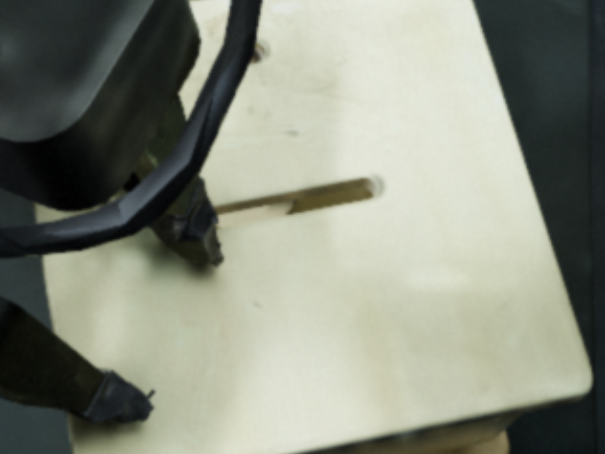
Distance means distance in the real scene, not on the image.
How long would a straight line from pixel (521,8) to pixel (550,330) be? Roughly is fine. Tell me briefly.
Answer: ~8 inches
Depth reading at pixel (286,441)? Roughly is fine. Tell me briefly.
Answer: 14 inches from the camera.
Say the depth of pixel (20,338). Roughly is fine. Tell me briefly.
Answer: Pixel (20,338) sits about 12 inches away.
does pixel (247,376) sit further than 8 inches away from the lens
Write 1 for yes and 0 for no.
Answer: 1
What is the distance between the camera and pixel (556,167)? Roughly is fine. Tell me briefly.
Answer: Close to 21 inches.
